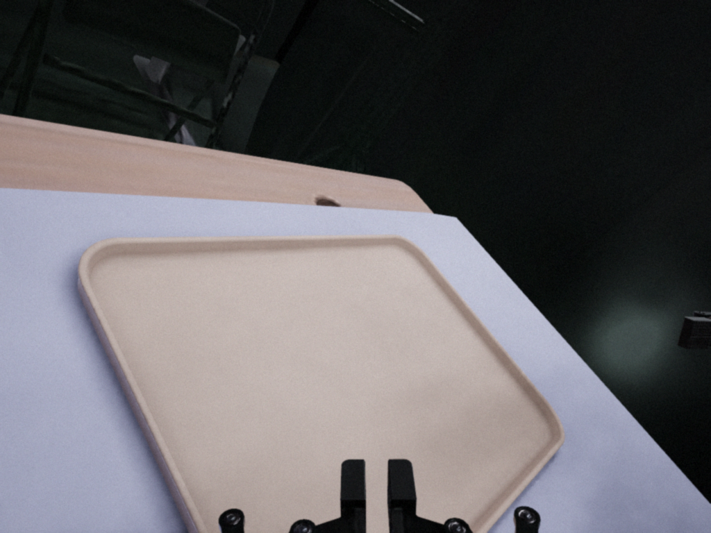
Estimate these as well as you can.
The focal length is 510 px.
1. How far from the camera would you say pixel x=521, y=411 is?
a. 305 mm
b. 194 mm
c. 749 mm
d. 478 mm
d. 478 mm
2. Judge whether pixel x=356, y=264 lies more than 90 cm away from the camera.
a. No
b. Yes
a. No
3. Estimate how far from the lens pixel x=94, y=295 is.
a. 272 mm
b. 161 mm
a. 272 mm
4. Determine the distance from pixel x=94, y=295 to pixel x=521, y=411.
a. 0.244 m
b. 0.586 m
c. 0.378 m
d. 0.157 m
c. 0.378 m
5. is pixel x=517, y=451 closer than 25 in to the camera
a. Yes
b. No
a. Yes
